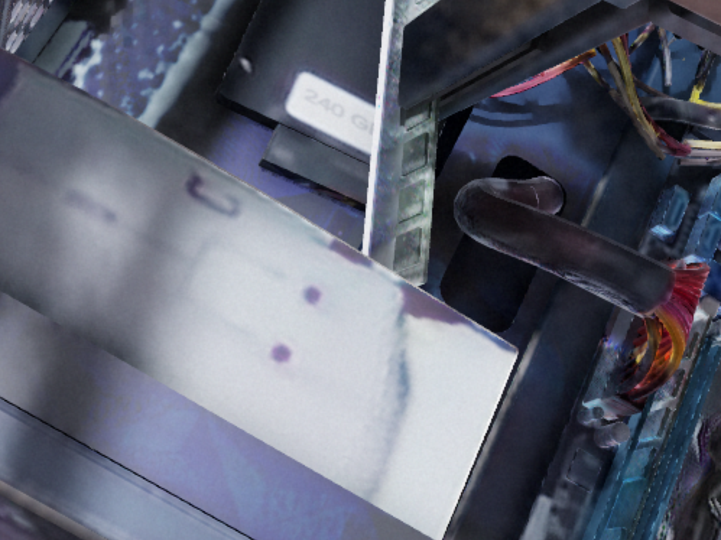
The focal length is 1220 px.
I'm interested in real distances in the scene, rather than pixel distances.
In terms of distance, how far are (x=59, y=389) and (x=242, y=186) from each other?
52mm

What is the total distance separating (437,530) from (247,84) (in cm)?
20.2

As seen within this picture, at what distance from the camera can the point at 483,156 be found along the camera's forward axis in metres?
0.41

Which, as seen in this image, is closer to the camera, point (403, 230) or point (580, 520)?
point (403, 230)

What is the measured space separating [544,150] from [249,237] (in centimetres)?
23.2

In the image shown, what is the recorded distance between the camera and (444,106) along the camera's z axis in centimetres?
33.9

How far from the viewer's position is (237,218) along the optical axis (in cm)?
20.7

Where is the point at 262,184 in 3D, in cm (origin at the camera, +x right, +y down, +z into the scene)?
(-3.0, -2.6, 37.3)

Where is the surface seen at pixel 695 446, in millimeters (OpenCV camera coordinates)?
(109, 57, 397)

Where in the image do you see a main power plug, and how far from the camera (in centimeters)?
(656, 342), 35.6 centimeters

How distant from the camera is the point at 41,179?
0.649ft

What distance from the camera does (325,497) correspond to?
0.18 metres

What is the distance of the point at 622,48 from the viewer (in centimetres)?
38.5

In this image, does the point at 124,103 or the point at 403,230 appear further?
the point at 124,103

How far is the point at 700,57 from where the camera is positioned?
1.480 ft

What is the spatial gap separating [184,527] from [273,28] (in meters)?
0.24

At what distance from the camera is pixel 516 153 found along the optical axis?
0.42m
